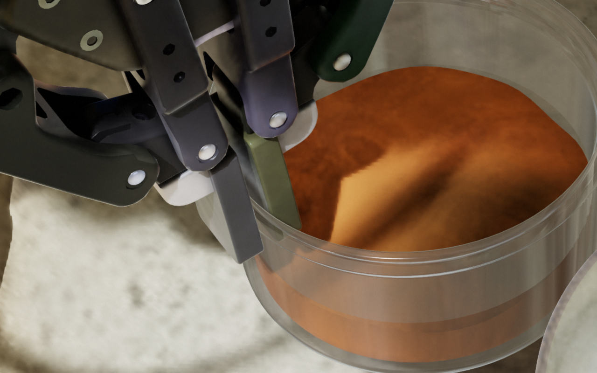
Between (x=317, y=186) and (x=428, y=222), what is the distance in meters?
0.030

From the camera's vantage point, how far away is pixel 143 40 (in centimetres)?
44.5

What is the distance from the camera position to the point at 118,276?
590mm

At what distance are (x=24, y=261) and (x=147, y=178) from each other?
0.422ft

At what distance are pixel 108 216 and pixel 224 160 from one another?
0.391 feet

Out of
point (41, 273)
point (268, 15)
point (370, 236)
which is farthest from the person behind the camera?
point (41, 273)

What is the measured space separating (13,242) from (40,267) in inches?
0.51

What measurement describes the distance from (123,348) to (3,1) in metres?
0.165

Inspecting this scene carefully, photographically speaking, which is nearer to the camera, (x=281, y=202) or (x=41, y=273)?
(x=281, y=202)

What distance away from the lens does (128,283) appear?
1.928 feet

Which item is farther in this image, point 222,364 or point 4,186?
point 4,186

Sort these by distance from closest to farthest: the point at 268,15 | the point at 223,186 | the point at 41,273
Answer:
1. the point at 268,15
2. the point at 223,186
3. the point at 41,273

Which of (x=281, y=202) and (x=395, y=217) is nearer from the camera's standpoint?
(x=281, y=202)

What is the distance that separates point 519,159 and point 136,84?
11.5cm

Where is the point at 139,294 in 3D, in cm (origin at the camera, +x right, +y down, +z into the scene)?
(-4.3, 2.9, 58.5)

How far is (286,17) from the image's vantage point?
462 mm

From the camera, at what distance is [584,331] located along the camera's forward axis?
0.490 metres

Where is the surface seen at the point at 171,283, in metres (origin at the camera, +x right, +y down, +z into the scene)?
(-0.034, 0.026, 0.587)

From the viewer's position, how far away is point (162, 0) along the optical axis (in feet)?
1.445

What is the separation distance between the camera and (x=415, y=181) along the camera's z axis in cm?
55.6

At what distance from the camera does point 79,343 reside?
1.885ft

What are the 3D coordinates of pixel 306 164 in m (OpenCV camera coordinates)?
(0.002, -0.006, 0.555)

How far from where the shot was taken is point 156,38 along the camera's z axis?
44.6 centimetres
